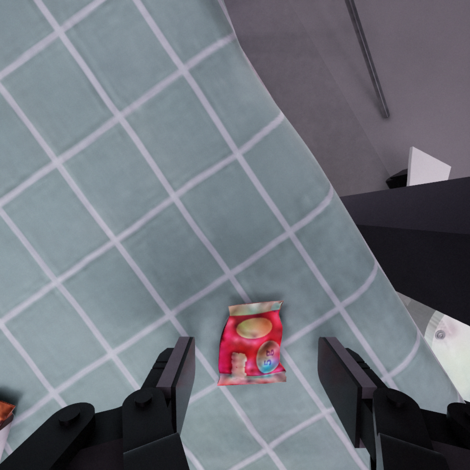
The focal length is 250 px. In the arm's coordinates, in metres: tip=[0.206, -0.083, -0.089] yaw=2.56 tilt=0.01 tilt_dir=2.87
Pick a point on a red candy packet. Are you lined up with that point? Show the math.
Red candy packet: pixel (255, 334)
Where the gripper would land: (255, 349)
Error right in the picture ~ 0.000 m
Error up in the picture ~ 0.009 m
Picture right, in the arm's axes = (cos(yaw), sin(yaw)) = (cos(2.56), sin(2.56)) = (-0.836, 0.549)
Picture up, in the arm's axes = (-sin(yaw), cos(yaw)) = (-0.549, -0.836)
Move = error right * picture right + error up * picture up = 0.000 * (-0.836, 0.549) + 0.009 * (-0.549, -0.836) = (-0.005, -0.008) m
Target = tip + move = (0.206, -0.083) + (-0.005, -0.008) = (0.201, -0.091) m
Distance to move = sqrt((-0.005)**2 + (-0.008)**2) = 0.009 m
Lined up (within 0.02 m)? 0.009 < 0.02, so yes
